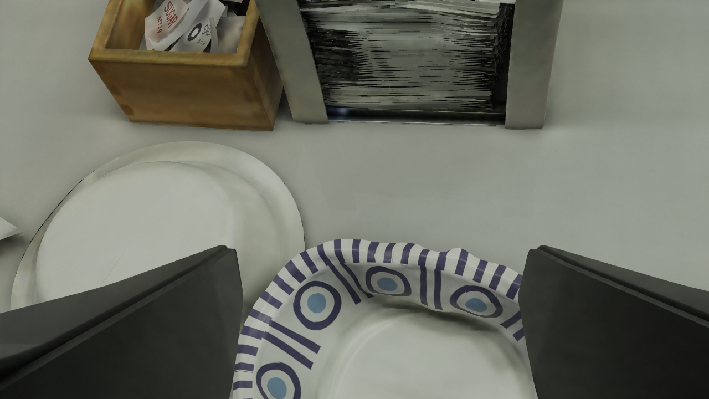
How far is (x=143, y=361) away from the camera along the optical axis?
66 mm

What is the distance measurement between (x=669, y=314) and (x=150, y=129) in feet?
1.374

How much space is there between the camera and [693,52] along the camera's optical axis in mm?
428

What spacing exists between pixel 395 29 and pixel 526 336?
0.895ft

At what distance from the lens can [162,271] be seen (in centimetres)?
8.3

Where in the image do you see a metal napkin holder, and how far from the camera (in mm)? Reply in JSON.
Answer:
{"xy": [297, 50], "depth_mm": 382}

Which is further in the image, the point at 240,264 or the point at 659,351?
the point at 240,264

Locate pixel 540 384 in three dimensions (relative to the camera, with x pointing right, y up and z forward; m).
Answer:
(0.025, -0.025, 0.104)

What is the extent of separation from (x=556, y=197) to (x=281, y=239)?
14.5 centimetres

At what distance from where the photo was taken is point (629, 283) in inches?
2.96

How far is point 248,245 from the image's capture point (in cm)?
38.3

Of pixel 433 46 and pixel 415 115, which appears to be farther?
pixel 415 115

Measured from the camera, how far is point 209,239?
1.224 feet

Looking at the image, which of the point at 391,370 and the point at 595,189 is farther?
the point at 595,189

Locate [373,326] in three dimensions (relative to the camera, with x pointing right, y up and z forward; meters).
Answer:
(0.009, -0.061, 0.373)

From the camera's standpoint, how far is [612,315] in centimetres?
7.7

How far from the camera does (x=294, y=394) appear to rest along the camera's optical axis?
1.173 feet

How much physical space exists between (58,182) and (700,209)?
1.142 feet

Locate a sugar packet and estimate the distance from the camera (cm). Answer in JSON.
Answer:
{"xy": [161, 25], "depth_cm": 41.8}
